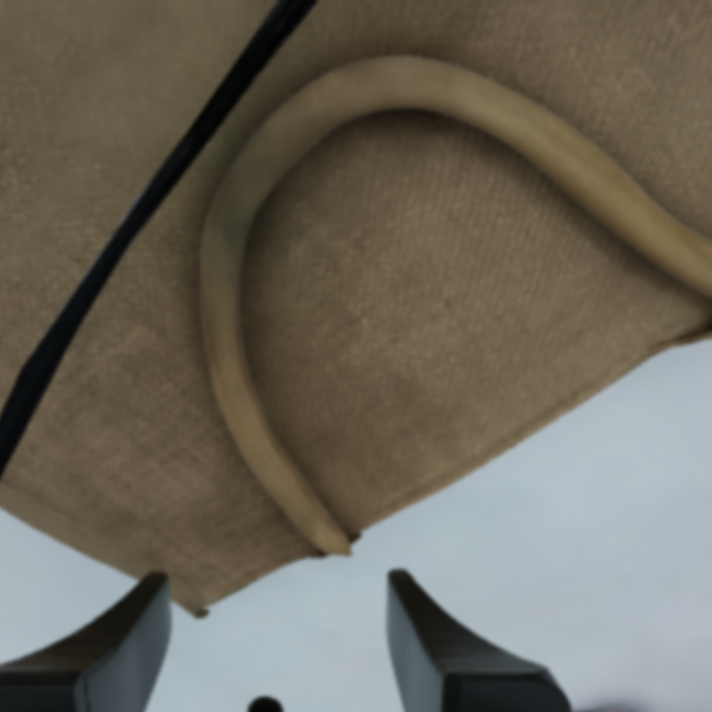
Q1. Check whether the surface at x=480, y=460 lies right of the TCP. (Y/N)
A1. Y

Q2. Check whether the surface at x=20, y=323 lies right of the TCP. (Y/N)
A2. N

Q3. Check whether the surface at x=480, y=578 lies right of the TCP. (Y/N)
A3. Y

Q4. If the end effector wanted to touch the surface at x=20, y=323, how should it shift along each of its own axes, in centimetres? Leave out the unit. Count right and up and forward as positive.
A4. [-9.7, +8.1, +5.5]

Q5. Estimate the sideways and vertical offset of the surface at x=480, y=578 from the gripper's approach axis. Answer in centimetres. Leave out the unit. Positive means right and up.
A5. [+10.8, -7.2]

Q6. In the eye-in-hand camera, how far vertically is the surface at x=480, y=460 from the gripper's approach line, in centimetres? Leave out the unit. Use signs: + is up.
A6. +2.7

